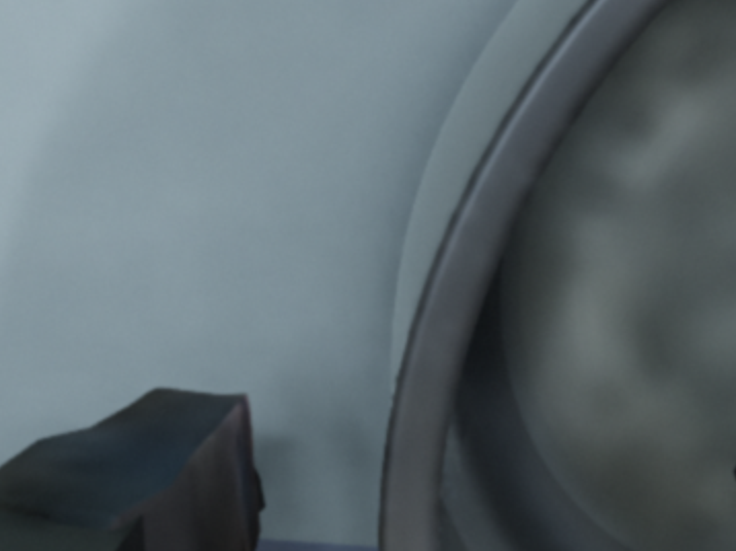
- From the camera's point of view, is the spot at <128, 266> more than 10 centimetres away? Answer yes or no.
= yes
